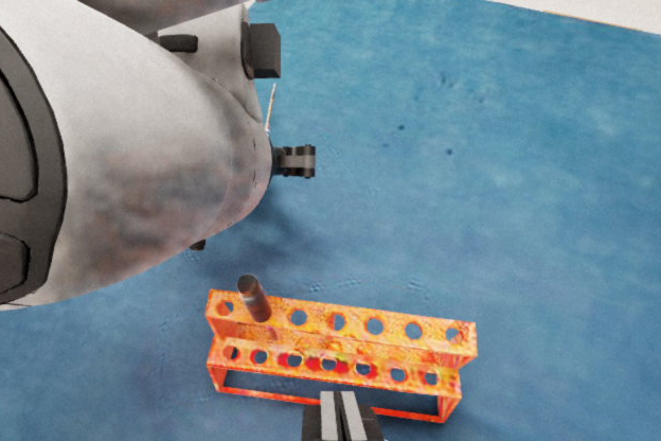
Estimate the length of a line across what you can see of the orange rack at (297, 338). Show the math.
True size ≈ 17.8 cm
Edges: (213, 339), (458, 372)
Apparent size = √((458 - 213)² + (372 - 339)²) = 247 px
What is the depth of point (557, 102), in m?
0.476
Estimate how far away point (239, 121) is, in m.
0.183
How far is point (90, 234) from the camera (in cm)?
8.7
